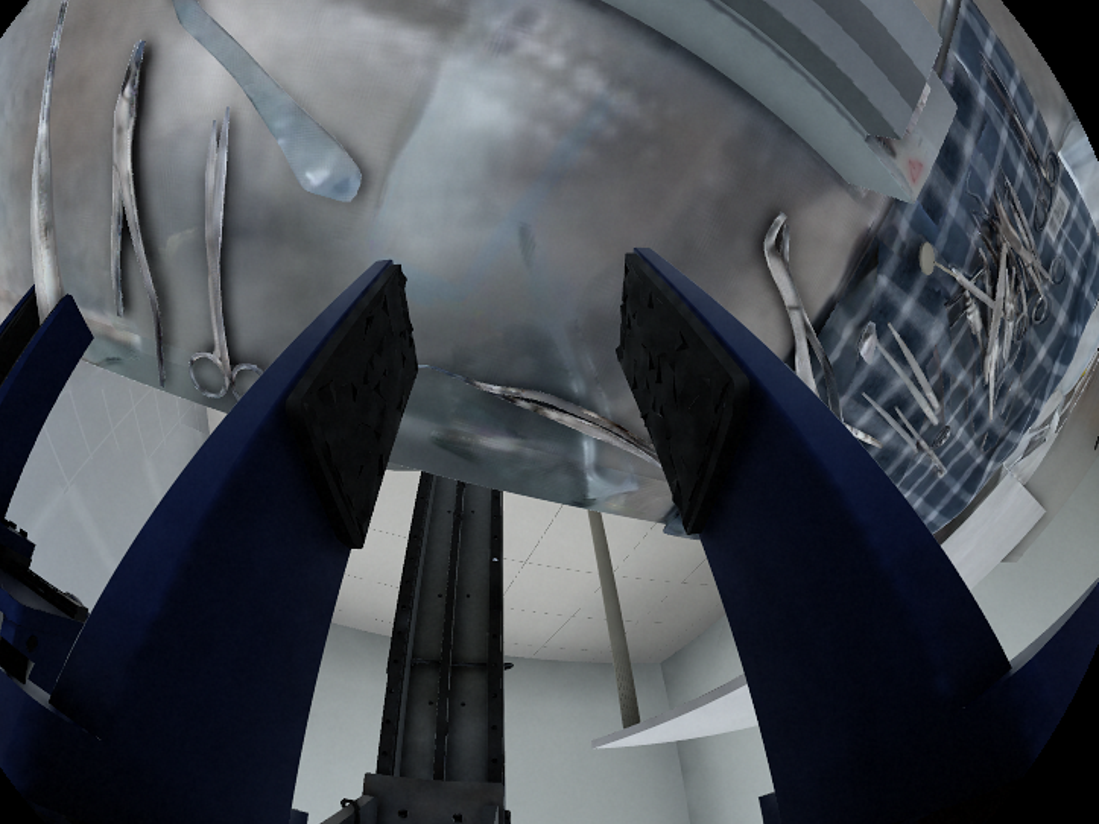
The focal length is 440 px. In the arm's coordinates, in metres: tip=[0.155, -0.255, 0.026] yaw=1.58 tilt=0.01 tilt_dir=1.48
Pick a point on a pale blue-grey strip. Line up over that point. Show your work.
Pale blue-grey strip: pixel (326, 166)
Spot straight below the gripper: (510, 222)
Gap right in the image ≈ -0.076 m
Gap up in the image ≈ 0.035 m
Image right, in the arm's axes = (cos(yaw), sin(yaw)) = (cos(1.58), sin(1.58)) = (-0.009, 1.000)
Image up, in the arm's axes = (-sin(yaw), cos(yaw)) = (-1.000, -0.009)
Move = gap right × image right + gap up × image up = -0.076 × (-0.009, 1.000) + 0.035 × (-1.000, -0.009) = (-0.034, -0.076) m
New position = tip + move = (0.155, -0.255) + (-0.034, -0.076) = (0.121, -0.331) m
Distance to move = √((-0.034)² + (-0.076)²) = 0.083 m
Lined up before the move (within 0.02 m)? 0.083 ≥ 0.02, so no
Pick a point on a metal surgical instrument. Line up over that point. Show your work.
Metal surgical instrument: pixel (120, 146)
Spot straight below the gripper: (510, 222)
Gap right in the image ≈ -0.188 m
Gap up in the image ≈ 0.079 m
Image right, in the arm's axes = (cos(yaw), sin(yaw)) = (cos(1.58), sin(1.58)) = (-0.009, 1.000)
Image up, in the arm's axes = (-sin(yaw), cos(yaw)) = (-1.000, -0.009)
Move = gap right × image right + gap up × image up = -0.188 × (-0.009, 1.000) + 0.079 × (-1.000, -0.009) = (-0.077, -0.189) m
New position = tip + move = (0.155, -0.255) + (-0.077, -0.189) = (0.078, -0.444) m
Distance to move = √((-0.077)² + (-0.189)²) = 0.204 m
Lined up before the move (within 0.02 m)? 0.204 ≥ 0.02, so no
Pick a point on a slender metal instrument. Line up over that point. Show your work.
Slender metal instrument: pixel (213, 195)
Spot straight below the gripper: (510, 222)
Gap right in the image ≈ -0.136 m
Gap up in the image ≈ 0.035 m
Image right, in the arm's axes = (cos(yaw), sin(yaw)) = (cos(1.58), sin(1.58)) = (-0.009, 1.000)
Image up, in the arm's axes = (-sin(yaw), cos(yaw)) = (-1.000, -0.009)
Move = gap right × image right + gap up × image up = -0.136 × (-0.009, 1.000) + 0.035 × (-1.000, -0.009) = (-0.034, -0.136) m
New position = tip + move = (0.155, -0.255) + (-0.034, -0.136) = (0.121, -0.391) m
Distance to move = √((-0.034)² + (-0.136)²) = 0.140 m
Lined up before the move (within 0.02 m)? 0.140 ≥ 0.02, so no
